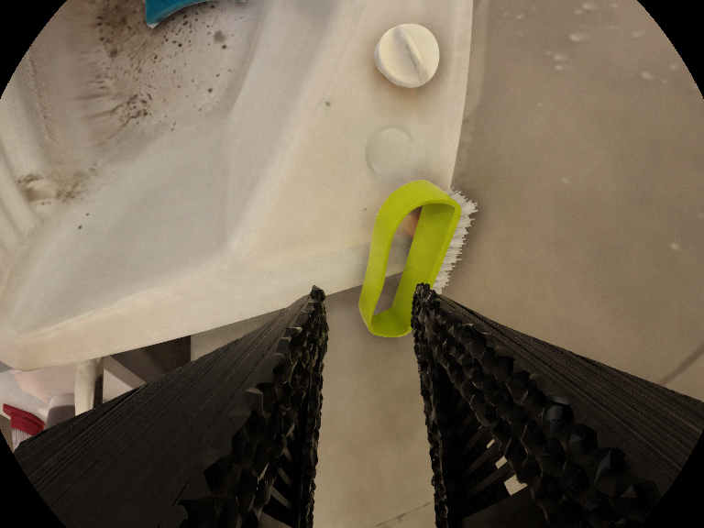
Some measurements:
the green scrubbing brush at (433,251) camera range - 13 cm
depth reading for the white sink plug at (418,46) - 7 cm
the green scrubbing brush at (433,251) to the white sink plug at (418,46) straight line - 10 cm
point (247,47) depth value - 21 cm
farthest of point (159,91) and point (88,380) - point (159,91)
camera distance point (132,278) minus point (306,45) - 2 cm
